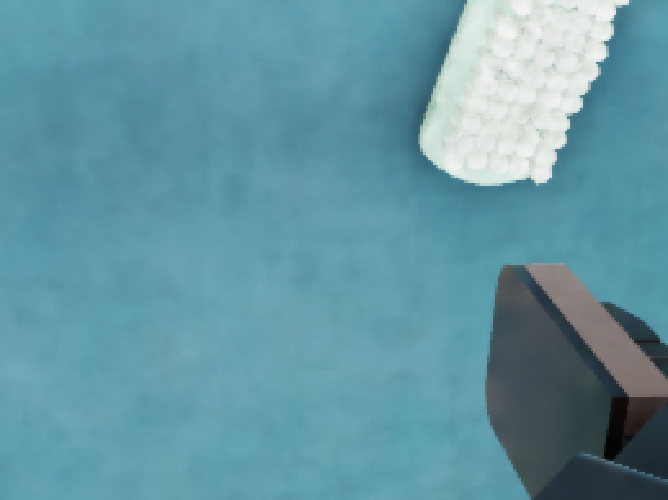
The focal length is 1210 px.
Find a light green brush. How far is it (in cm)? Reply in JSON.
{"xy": [496, 109], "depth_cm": 30.1}
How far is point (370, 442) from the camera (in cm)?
37.1
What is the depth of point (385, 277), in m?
0.345
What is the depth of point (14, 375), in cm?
36.1
